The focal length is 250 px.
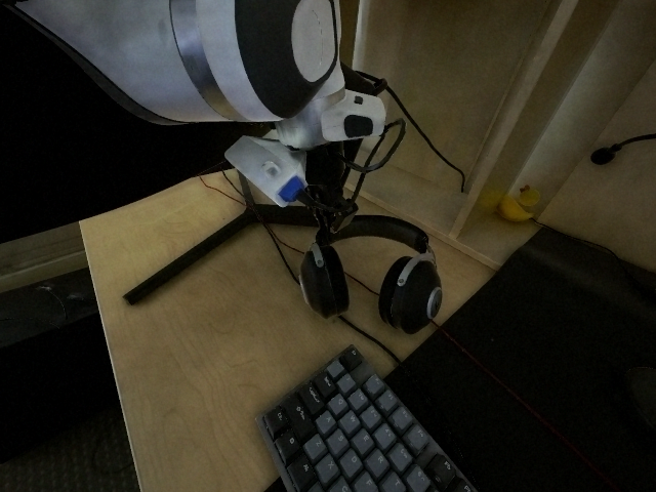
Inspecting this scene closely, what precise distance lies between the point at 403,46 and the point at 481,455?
0.869m

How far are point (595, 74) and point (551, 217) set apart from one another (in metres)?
0.283

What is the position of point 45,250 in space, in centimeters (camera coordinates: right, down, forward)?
(-127.0, 2.1, 110.3)

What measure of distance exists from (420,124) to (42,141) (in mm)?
767

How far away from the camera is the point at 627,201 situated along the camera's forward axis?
47.1 cm

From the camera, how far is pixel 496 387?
0.306 meters

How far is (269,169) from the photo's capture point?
24.5 centimetres

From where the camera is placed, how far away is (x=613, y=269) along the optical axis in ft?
1.564

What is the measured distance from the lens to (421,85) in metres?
0.671

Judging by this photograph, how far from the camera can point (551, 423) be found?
0.279 meters

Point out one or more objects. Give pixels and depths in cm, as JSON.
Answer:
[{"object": "black cable", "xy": [392, 93], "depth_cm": 40.4}, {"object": "black headphones", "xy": [413, 311], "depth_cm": 30.8}, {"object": "small yellow duck", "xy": [506, 204], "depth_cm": 59.5}, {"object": "black desk mat", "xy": [552, 361], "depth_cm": 33.8}]

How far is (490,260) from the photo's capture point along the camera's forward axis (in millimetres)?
481

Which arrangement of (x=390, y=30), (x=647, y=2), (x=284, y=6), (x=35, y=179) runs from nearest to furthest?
1. (x=284, y=6)
2. (x=35, y=179)
3. (x=647, y=2)
4. (x=390, y=30)

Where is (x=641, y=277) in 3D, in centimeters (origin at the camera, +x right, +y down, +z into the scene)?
(59.2, 5.9, 46.4)

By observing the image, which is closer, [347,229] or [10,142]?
[10,142]

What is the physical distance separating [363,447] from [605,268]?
583mm

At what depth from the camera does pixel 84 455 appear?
0.792 m

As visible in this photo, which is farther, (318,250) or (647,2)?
(647,2)
